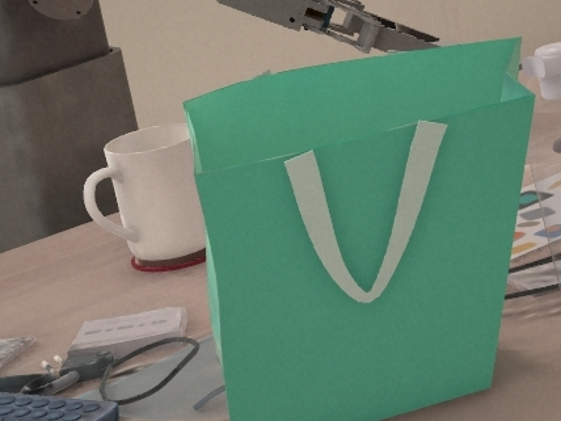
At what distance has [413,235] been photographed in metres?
1.876

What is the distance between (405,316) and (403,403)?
7.7 cm

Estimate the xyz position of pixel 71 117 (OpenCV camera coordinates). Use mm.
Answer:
(-208, -93, 2689)

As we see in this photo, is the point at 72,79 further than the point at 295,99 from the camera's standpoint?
Yes

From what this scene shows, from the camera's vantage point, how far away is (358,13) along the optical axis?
8.190ft

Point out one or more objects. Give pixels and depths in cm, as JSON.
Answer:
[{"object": "green tote bag", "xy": [319, 314], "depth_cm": 188.6}]

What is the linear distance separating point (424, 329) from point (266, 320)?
12.4 centimetres

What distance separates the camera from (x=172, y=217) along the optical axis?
7.874 feet

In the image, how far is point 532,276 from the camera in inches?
85.94

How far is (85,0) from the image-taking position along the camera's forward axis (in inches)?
95.03

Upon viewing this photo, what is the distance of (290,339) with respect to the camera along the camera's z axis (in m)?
1.889

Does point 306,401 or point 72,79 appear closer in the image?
point 306,401

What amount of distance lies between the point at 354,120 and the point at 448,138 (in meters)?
0.152

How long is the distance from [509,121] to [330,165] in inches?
5.12

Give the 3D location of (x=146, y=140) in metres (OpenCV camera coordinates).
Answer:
(-0.122, -0.063, 2.464)

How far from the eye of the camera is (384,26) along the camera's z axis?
2.501m

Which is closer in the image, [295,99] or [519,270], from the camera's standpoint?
[295,99]

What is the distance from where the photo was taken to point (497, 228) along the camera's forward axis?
1.898 metres
